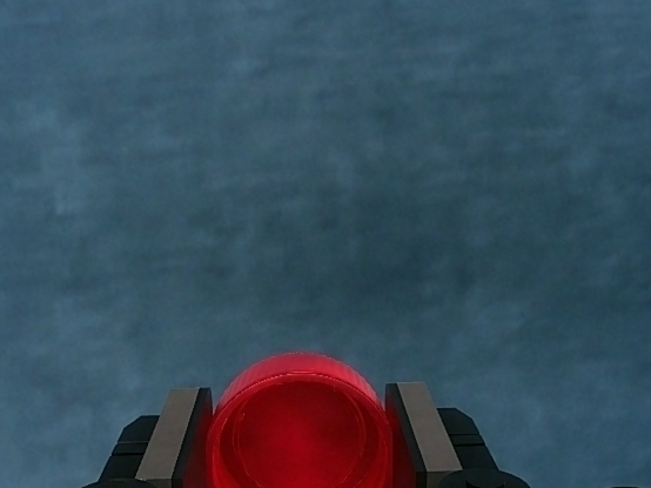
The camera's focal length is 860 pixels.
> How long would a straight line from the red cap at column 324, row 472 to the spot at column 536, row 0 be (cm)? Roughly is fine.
14 centimeters
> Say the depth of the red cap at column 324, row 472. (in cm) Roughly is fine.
16 centimeters
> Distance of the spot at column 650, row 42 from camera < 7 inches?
nope
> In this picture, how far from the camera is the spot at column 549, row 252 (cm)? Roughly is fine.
24 centimeters
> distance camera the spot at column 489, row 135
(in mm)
236 millimeters
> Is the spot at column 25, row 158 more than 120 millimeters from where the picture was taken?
yep
